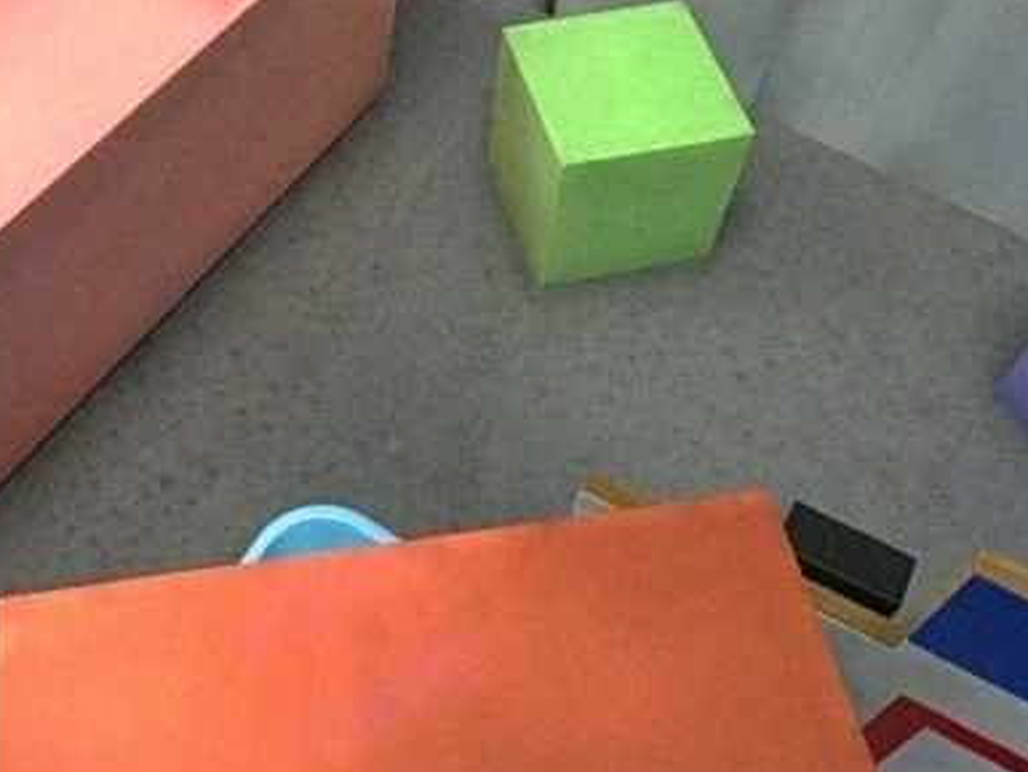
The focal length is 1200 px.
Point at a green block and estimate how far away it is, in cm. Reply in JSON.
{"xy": [570, 161], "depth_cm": 34.8}
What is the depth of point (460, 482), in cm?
35.8
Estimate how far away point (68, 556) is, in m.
0.345
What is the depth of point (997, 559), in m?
0.125
